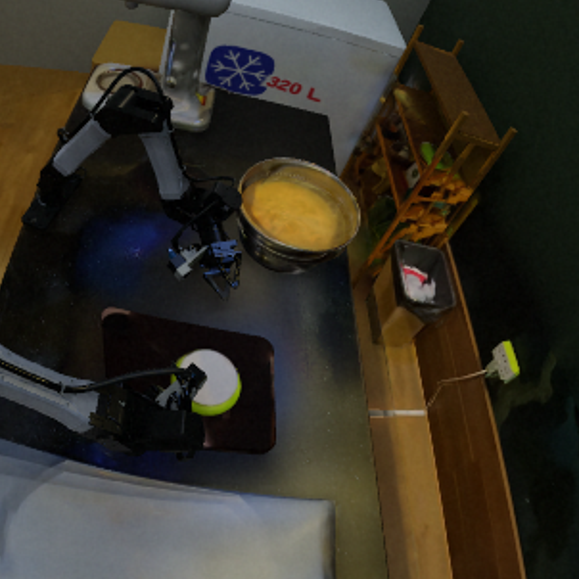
Compared to point (257,411), how much farther from the lens is point (424,296)?
Approximately 122.3 cm.
Seen from the camera, which is farther off, the trash bin located at (399,311) or point (217,372)?
The trash bin located at (399,311).
how far past the round metal container located at (278,236) is point (376,288), depth-wise
Approximately 116.7 cm.
Is point (403,332) farther from the camera than point (114,514), or is it the other way around?
Point (403,332).
So how far away from us is point (127,332) in this picture?
Approximately 97.9 cm.
